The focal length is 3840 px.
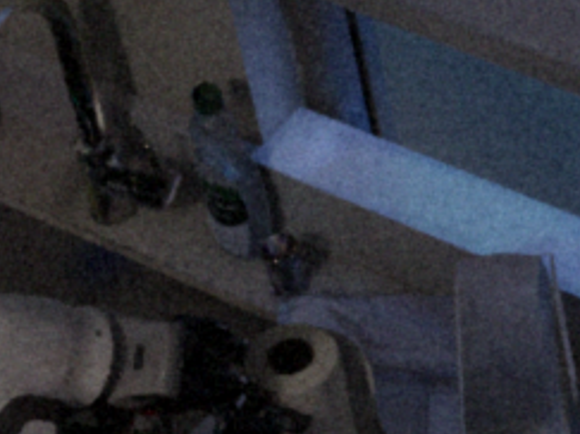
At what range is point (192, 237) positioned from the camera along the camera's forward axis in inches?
164.46

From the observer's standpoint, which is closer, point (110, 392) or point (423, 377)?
point (110, 392)

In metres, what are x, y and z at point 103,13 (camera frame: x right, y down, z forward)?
(-0.200, -0.220, 4.131)

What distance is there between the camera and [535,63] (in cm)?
378.9

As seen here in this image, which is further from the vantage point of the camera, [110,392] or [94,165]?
[94,165]

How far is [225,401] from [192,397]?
0.03 m

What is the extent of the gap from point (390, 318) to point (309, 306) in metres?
0.09

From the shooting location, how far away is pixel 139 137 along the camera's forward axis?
4.21m

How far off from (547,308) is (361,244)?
0.34 metres

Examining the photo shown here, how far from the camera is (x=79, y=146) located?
4.15 metres

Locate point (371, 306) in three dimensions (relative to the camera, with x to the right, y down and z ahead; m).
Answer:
(0.084, 0.093, 4.003)

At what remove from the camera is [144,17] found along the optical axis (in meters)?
4.09

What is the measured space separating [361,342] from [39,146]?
53.7 cm

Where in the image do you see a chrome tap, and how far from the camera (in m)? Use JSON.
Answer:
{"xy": [110, 208], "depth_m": 4.193}

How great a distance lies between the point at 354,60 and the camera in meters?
4.13

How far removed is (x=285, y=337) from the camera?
3.40 metres

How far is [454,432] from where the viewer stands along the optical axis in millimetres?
3913

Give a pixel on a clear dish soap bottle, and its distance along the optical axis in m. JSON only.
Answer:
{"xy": [242, 232], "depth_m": 4.097}
